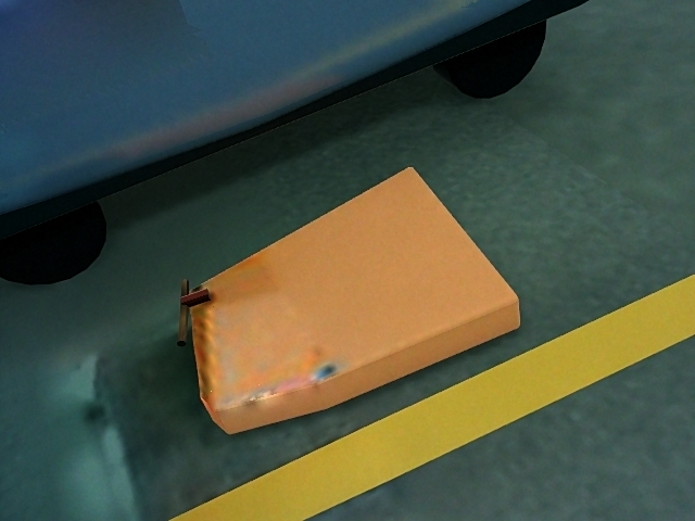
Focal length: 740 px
Q: How far is the orange box at [285, 320] from where the picture was taken (mm)?
A: ~553 millimetres.
Q: Depth reading at the point at [405, 350] (mm)?
A: ~515 millimetres.
Q: the depth at the point at [357, 391] (mm)?
A: ~524 millimetres.
